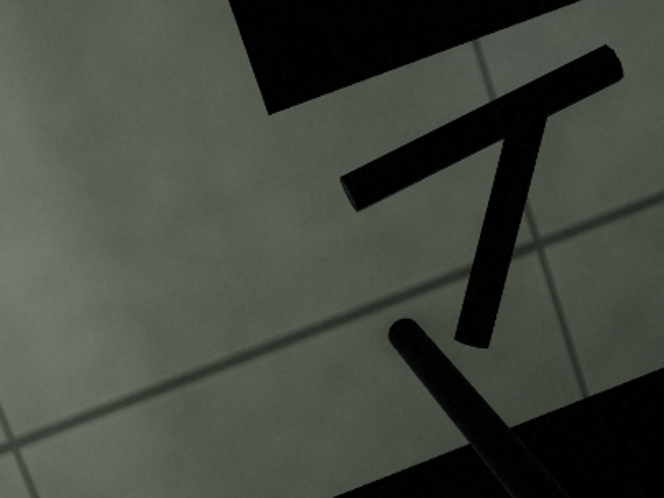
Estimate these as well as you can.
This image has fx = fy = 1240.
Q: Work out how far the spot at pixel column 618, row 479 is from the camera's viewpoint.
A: The depth is 94.9 cm.
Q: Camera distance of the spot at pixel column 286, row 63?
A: 84.2 cm or so.
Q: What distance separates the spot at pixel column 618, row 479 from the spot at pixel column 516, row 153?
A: I get 27.9 cm.
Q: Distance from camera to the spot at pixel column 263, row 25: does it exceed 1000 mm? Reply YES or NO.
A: NO
